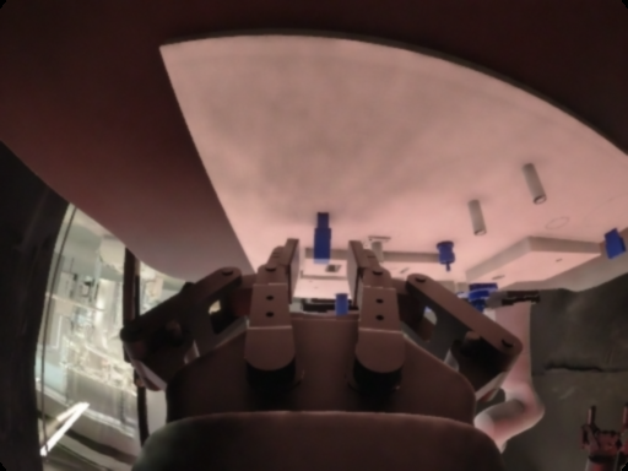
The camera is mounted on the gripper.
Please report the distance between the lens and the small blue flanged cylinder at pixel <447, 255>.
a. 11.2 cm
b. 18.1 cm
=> b
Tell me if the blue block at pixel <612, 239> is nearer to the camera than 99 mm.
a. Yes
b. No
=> b
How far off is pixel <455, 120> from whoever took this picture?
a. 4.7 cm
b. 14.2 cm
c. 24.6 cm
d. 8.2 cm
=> d
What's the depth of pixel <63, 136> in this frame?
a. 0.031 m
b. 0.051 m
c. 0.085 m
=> c
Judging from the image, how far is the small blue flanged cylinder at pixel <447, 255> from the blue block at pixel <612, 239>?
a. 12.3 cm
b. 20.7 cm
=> b
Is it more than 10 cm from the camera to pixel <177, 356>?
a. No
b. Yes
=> a
